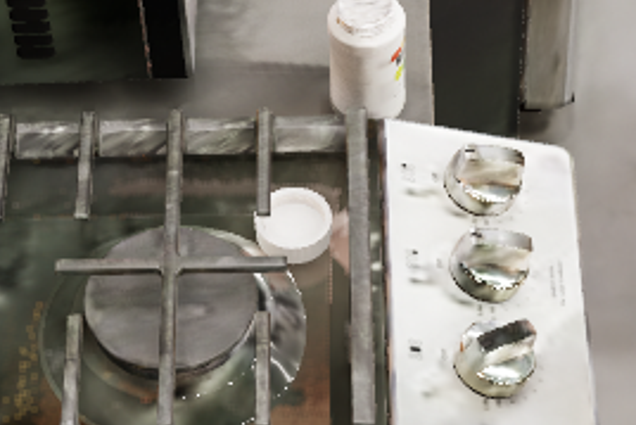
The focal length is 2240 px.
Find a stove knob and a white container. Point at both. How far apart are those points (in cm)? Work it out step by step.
Stove knob: pixel (509, 350), depth: about 136.1 cm
White container: pixel (359, 24), depth: about 151.2 cm
Offset across the image: about 22.6 cm
Depth offset = 151.2 - 136.1 = 15.1 cm
Straight-line distance = sqrt(offset across the image^2 + depth offset^2) = sqrt(22.6^2 + 15.1^2) = 27.2 cm
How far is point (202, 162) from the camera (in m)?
1.503
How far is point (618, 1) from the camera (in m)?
2.768
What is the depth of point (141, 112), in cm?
162.0
